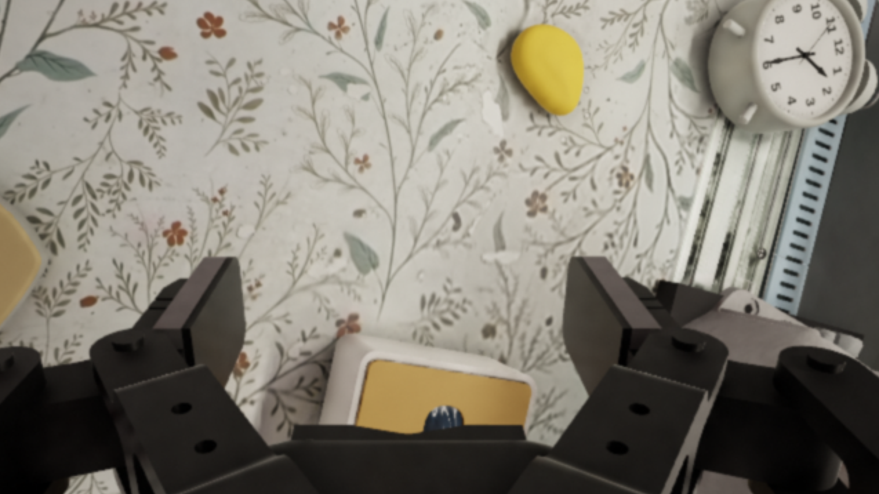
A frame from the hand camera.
Looking at the image, is the rectangular box seen at column 336, row 407 situated on the gripper's left or right?
(A) left
(B) right
-> (A)
What about pixel column 116, row 76, within 500 mm of the jaw tips?
(A) Yes
(B) No
-> (A)
Tell me the gap between the fingertips and pixel column 14, row 253.
(A) 286 mm
(B) 566 mm
-> (A)
how far ahead along the gripper direction is the rectangular box seen at column 336, row 407
(A) 438 mm
(B) 896 mm
(C) 214 mm
-> (C)
